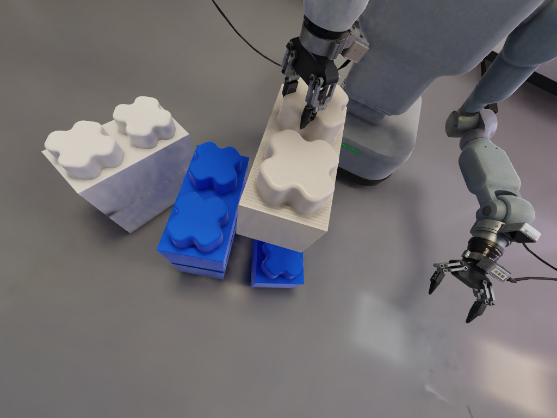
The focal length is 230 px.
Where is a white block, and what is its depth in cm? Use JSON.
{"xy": [297, 208], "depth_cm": 35.5}
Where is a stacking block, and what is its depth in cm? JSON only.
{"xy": [156, 157], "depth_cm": 61.9}
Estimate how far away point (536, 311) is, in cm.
100.5
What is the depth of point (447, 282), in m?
0.969
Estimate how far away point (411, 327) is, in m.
0.858
